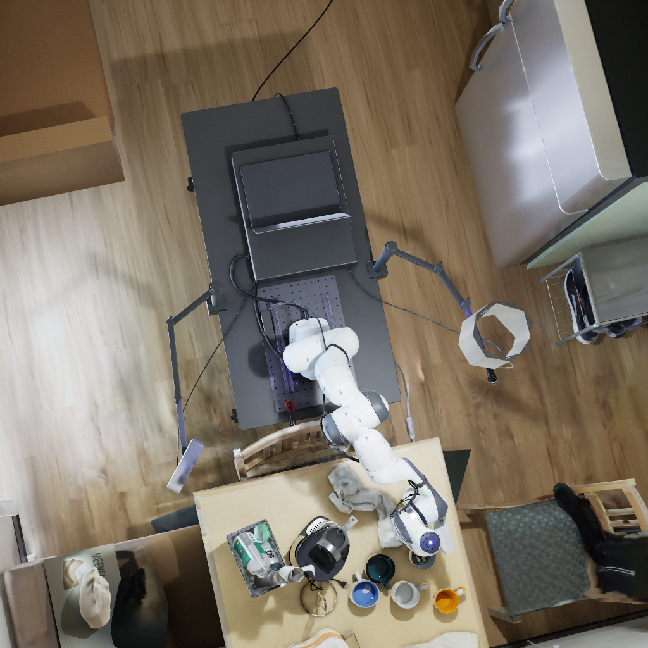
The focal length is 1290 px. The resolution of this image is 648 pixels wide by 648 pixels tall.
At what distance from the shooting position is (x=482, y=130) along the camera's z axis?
514.1cm

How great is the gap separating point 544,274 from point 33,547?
8.017 feet

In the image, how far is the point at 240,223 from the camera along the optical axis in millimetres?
4714

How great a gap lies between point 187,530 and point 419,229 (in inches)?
65.35

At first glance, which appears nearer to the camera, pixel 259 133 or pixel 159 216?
pixel 259 133

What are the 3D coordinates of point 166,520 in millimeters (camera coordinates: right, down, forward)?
(-640, 797, 5213)

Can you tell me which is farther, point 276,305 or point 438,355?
point 438,355

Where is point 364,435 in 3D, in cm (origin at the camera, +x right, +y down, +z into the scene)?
(12.7, 34.4, 398.4)

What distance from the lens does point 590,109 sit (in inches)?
152.88

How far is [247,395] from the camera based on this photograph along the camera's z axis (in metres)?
4.632

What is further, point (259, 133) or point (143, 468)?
point (143, 468)

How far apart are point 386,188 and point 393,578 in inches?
70.58

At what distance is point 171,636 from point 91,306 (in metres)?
1.442

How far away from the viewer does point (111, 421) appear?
535.8 centimetres

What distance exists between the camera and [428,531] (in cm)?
407.8

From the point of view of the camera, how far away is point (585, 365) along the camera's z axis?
5537 mm

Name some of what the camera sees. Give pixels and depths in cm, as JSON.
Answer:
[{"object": "tall white mug", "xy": [404, 591], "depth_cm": 458.5}, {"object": "dark green mug", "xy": [380, 574], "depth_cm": 458.7}, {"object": "coffee machine", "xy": [310, 548], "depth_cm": 427.2}, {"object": "laptop", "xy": [295, 204], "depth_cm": 462.8}, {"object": "dark grey flat box", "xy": [269, 261], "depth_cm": 461.2}]

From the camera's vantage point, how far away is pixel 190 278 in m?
5.460
